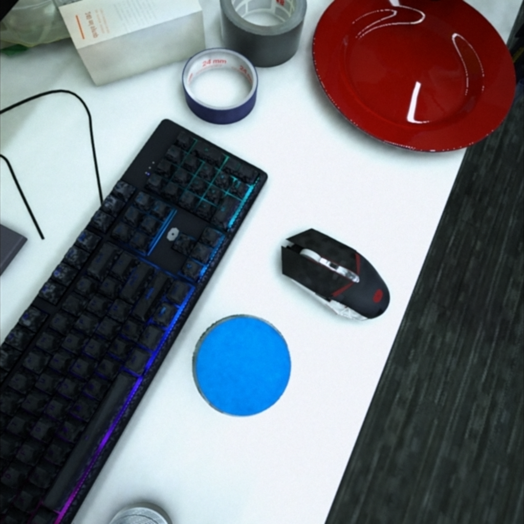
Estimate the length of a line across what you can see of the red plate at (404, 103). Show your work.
Real size ≈ 25.6 cm
Opposite edges: (316, 76), (515, 76)
Apparent size = 515 - 316 = 199 px
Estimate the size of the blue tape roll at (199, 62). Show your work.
Real size ≈ 9.1 cm
Opposite edges: (220, 48), (220, 124)
Apparent size = 124 - 48 = 76 px
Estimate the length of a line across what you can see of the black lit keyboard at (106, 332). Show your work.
Real size ≈ 13.1 cm
Opposite edges: (37, 293), (163, 364)
Apparent size = sqrt((163 - 37)^2 + (364 - 293)^2) = 145 px
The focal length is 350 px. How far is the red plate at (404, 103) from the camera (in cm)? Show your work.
Depth = focal length * real size / apparent size = 350 * 25.6 / 199 = 45.0 cm
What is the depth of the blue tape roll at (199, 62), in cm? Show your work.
Depth = focal length * real size / apparent size = 350 * 9.1 / 76 = 41.9 cm
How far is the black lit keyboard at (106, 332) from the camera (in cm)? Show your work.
Depth = focal length * real size / apparent size = 350 * 13.1 / 145 = 31.6 cm
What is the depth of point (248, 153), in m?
0.406
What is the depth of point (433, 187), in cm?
41.6
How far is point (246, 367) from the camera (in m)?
0.217
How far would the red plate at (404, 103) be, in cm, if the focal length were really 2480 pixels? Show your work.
Depth = focal length * real size / apparent size = 2480 * 25.6 / 199 = 319.0 cm
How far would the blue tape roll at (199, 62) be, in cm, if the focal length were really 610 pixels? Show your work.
Depth = focal length * real size / apparent size = 610 * 9.1 / 76 = 73.0 cm
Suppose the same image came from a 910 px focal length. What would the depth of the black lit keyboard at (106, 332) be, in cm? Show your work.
Depth = focal length * real size / apparent size = 910 * 13.1 / 145 = 82.2 cm
